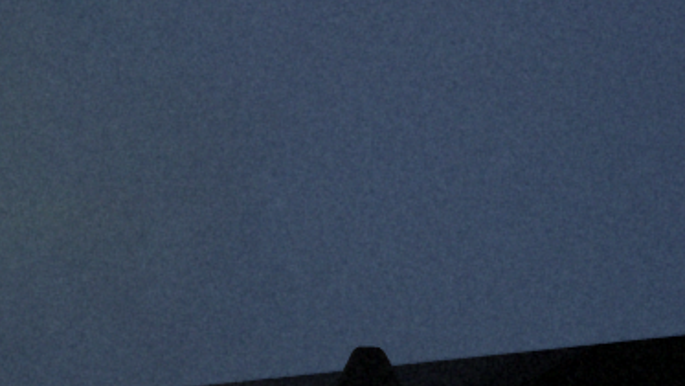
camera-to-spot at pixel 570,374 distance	712 millimeters.
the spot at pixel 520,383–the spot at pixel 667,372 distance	162 millimeters.
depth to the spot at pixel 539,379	712 millimeters.
